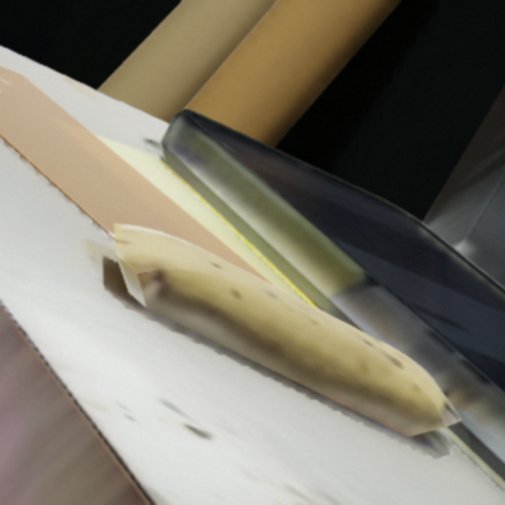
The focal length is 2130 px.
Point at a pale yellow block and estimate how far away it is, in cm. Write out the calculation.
Location: (291, 351)
Edges: (115, 248), (459, 421)
Span in the image = sqrt((459 - 115)^2 + (421 - 248)^2) = 385 px
True span: about 6.8 cm
Depth = focal length * true span / span in the image = 2130 * 6.8 / 385 = 37.6 cm
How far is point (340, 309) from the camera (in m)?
0.416
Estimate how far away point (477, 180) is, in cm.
56.5
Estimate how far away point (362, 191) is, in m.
0.523
